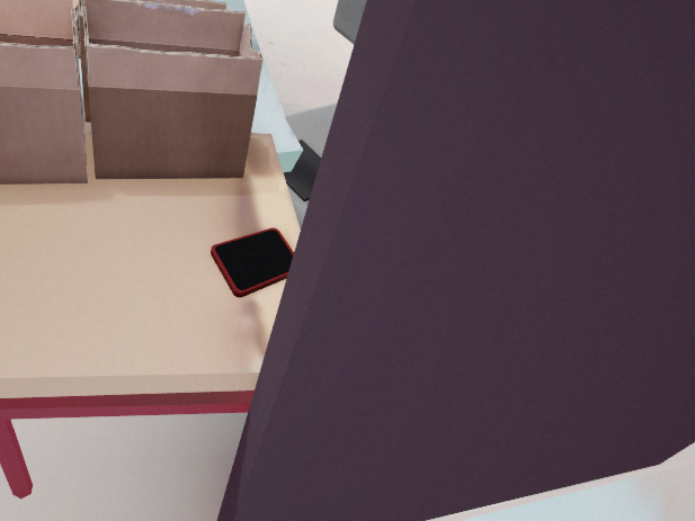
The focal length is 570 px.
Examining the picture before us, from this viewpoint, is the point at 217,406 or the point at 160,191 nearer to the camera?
the point at 160,191

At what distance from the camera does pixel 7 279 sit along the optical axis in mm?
623

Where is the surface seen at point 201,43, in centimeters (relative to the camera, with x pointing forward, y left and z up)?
(76.1, 19.8, 29.2)

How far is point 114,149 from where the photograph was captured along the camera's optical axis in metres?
0.72

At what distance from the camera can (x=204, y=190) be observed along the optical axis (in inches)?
31.27

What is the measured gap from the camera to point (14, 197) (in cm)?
69.9

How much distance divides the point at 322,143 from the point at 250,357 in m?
1.02

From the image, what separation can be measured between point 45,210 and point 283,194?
31.1cm

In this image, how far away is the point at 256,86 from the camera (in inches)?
28.16

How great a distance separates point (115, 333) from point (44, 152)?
0.825 ft

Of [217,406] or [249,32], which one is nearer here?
[249,32]

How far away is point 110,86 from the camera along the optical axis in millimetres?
656

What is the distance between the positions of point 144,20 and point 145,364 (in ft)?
1.42

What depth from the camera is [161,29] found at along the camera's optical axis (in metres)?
0.73

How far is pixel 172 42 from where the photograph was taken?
747mm

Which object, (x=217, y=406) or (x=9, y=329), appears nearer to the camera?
(x=9, y=329)

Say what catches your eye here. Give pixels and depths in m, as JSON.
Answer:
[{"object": "brown box", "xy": [185, 115], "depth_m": 0.717}, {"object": "black phone", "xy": [244, 259], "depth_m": 0.719}]

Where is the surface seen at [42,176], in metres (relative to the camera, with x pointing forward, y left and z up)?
(0.712, 0.385, 0.106)
